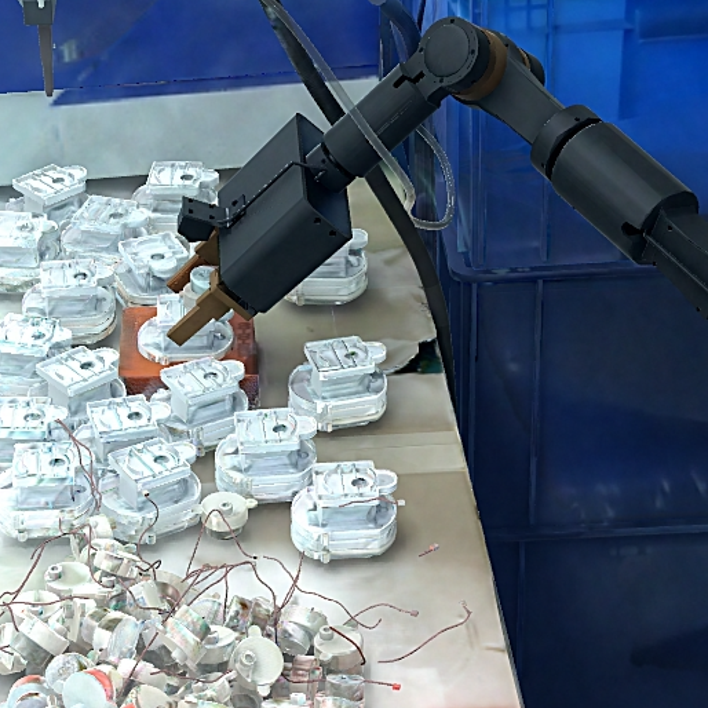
[request] Does the camera see the spot at pixel (518, 591) at a greater distance than the spot at pixel (57, 33)?
[reply] yes
[request] How far away from the viewer does the white housing @ (61, 287) sit? Measure in m. Just the number.
[reply] 2.13
[request] The spot at pixel (564, 645) from the white housing @ (61, 287), distance? Measure in m. Just the number.
[reply] 0.87
[request] closer one? the spot at pixel (564, 645) / the spot at pixel (179, 493)
[reply] spot at pixel (179, 493)
[request] Tell me the distance from the viewpoint to the spot at pixel (561, 37). Measure in m. Just the number.
[reply] 2.44
[request] What is the distance between the camera and the spot at pixel (623, 84)? Measure in m. Just the number.
[reply] 2.47
[request] Given 4 meters, is the spot at pixel (570, 90) nearer the camera than that?
[reply] yes
